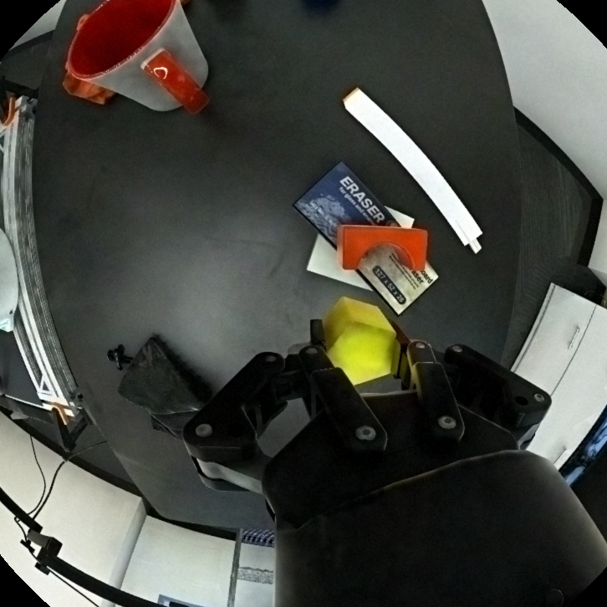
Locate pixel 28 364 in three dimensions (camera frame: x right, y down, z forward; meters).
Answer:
(-0.457, 0.097, 0.279)

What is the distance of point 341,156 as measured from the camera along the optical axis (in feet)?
0.71

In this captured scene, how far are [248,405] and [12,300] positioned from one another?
0.42m

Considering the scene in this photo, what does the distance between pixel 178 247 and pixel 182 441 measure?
262mm

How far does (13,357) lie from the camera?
27.4 cm

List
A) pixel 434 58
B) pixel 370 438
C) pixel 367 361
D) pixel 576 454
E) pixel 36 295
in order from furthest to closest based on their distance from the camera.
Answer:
1. pixel 576 454
2. pixel 36 295
3. pixel 434 58
4. pixel 367 361
5. pixel 370 438

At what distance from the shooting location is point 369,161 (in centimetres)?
21.9

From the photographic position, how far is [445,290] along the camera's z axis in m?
0.26

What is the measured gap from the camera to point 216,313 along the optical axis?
0.856 feet

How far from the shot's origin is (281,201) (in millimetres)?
229

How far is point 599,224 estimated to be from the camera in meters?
0.90

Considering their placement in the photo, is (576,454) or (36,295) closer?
(36,295)

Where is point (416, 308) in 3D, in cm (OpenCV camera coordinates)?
(11.7, 0.4, 26.4)

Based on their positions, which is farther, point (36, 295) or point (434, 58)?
point (36, 295)

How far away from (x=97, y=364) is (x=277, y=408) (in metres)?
0.31

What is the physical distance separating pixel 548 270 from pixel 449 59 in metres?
1.56

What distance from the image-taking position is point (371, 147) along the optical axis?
0.21 metres

